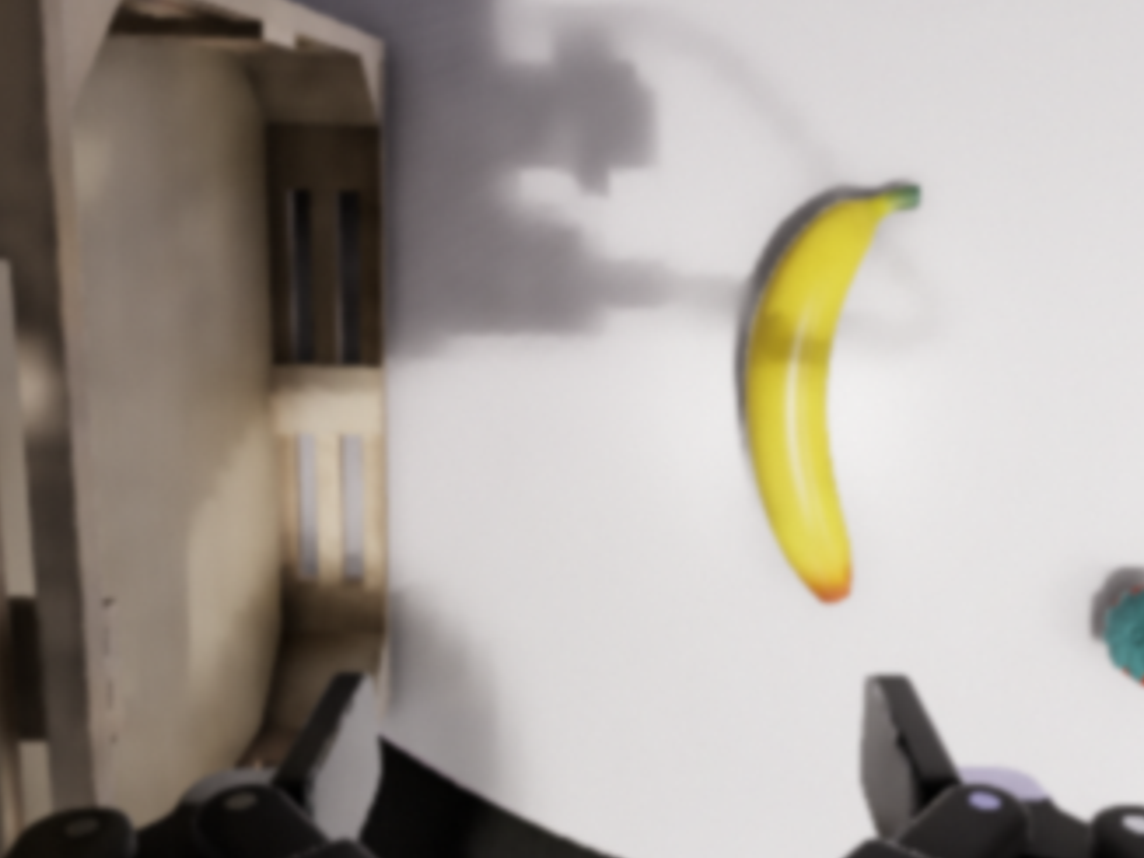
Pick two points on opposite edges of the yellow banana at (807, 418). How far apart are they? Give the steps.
Actual span ≈ 15.3 cm
Edges: (783, 556), (846, 200)
Span in pixels = √((846 − 783)² + (556 − 200)²) = 362 px
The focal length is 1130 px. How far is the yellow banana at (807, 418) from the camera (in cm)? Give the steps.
Distance = focal length × actual span / span in pixels = 1130 × 15.3 / 362 = 47.8 cm
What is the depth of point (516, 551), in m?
0.517
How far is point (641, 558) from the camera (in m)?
0.518
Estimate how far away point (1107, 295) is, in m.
0.497
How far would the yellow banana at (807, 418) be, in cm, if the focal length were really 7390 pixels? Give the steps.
Distance = focal length × actual span / span in pixels = 7390 × 15.3 / 362 = 312.3 cm
